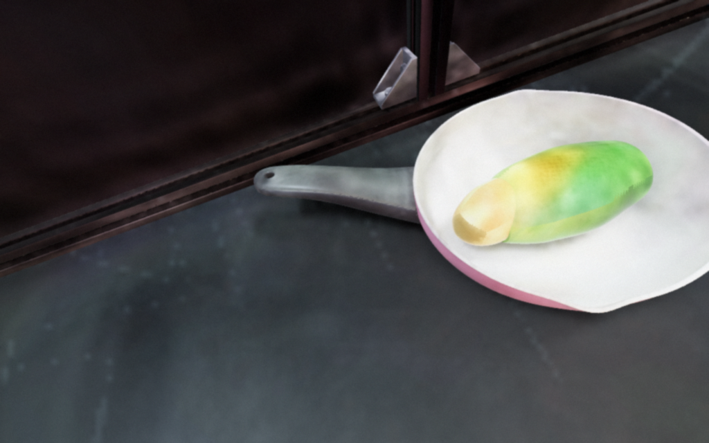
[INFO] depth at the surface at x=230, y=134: 18.7 cm
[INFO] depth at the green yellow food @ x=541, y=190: 10.3 cm
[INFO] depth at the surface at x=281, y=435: 10.6 cm
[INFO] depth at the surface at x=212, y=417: 11.5 cm
